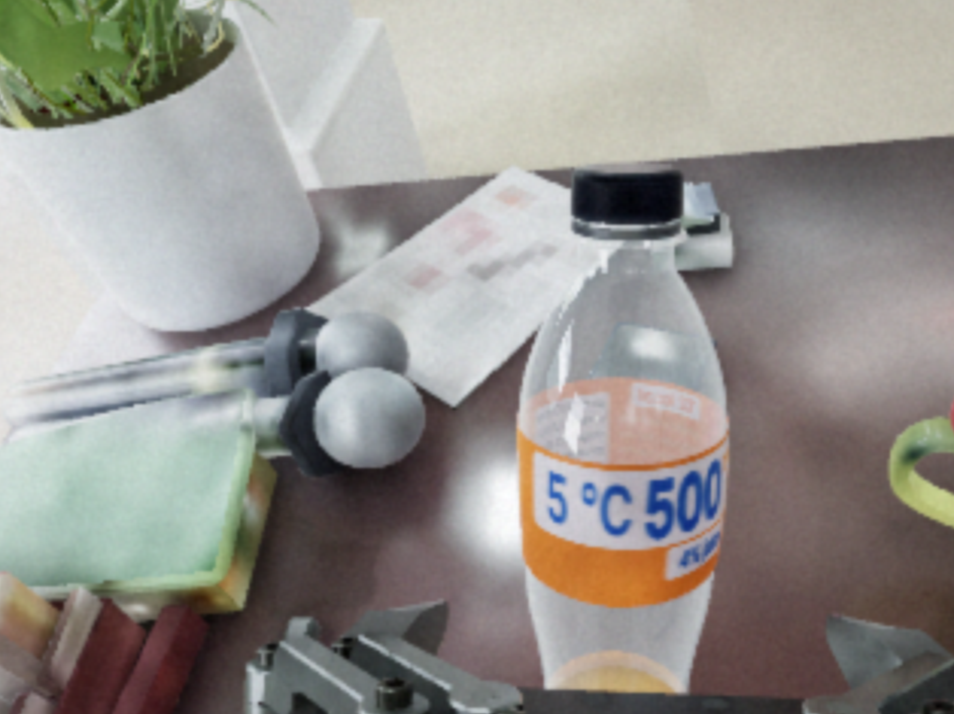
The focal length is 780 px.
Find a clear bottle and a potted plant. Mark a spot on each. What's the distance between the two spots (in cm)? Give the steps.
Clear bottle: pixel (584, 469), depth ~ 21.1 cm
Potted plant: pixel (107, 147), depth ~ 43.9 cm
Gap in the image plane ~ 30.5 cm
Depth gap = 43.9 - 21.1 = 22.8 cm
Total distance = sqrt(gap in the image plane**2 + depth gap**2) = sqrt(30.5**2 + 22.8**2) = 38.1 cm
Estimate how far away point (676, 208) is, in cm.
20.6
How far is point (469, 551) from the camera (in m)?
0.401
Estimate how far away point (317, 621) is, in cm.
38.5
